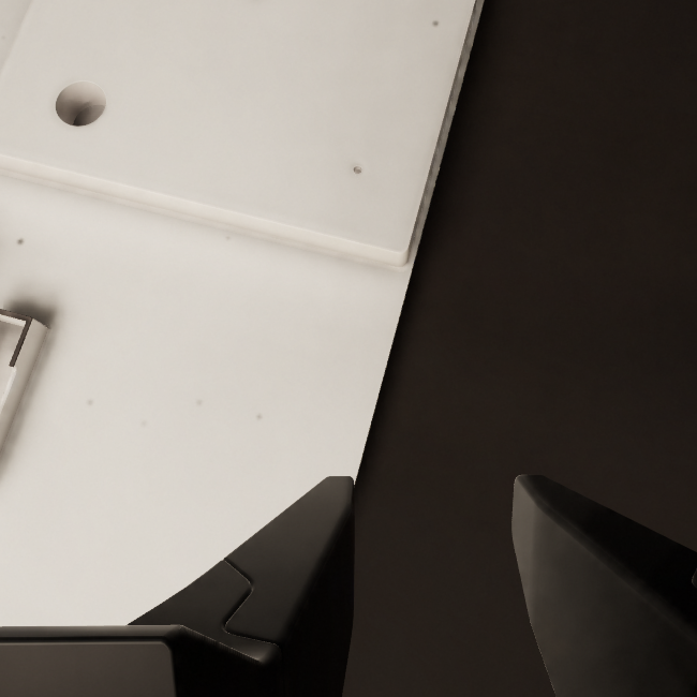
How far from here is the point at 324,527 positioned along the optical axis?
3.34 inches

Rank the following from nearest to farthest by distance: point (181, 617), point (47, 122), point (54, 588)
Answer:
point (181, 617)
point (54, 588)
point (47, 122)

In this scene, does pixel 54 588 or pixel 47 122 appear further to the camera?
pixel 47 122

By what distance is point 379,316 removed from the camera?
0.780 ft

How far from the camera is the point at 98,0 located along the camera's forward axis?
25.5 cm

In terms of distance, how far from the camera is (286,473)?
0.227m

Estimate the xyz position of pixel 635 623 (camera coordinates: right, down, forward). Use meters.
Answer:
(0.027, 0.026, 0.068)

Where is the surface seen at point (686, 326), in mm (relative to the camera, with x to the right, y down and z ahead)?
(114, -7, 239)

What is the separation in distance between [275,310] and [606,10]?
0.170 metres

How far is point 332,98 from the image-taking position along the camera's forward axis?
0.795 ft

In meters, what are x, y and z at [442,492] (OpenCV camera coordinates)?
(0.030, 0.046, 0.229)

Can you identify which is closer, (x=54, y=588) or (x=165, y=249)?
(x=54, y=588)

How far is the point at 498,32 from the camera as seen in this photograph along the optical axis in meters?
0.269

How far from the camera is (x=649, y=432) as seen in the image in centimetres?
23.1

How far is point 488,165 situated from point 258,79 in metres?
0.085

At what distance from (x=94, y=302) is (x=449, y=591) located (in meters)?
0.148

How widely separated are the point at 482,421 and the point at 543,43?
145mm

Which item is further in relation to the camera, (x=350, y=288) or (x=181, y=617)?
(x=350, y=288)

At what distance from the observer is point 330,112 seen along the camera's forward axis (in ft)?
0.791

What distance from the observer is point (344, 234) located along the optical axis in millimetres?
230

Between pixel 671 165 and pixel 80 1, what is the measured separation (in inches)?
8.49

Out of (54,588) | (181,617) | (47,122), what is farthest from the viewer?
(47,122)

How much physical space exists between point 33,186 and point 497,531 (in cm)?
19.5
